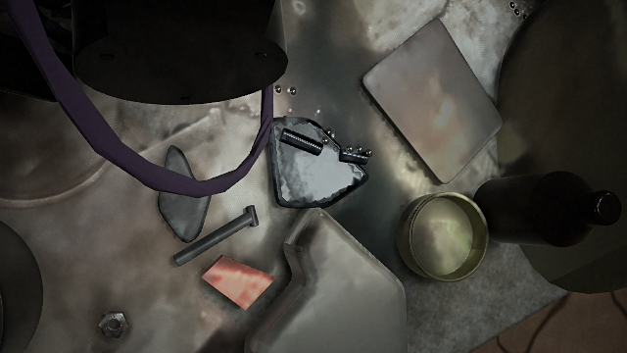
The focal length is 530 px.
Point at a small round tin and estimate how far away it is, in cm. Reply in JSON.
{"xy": [450, 254], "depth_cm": 37.4}
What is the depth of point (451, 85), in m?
0.383
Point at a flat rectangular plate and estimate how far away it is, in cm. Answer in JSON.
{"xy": [449, 134], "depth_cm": 37.9}
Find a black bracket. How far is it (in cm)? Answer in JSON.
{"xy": [295, 142], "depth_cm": 34.0}
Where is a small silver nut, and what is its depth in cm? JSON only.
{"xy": [109, 333], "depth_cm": 30.8}
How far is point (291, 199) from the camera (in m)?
0.341
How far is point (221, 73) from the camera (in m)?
0.149
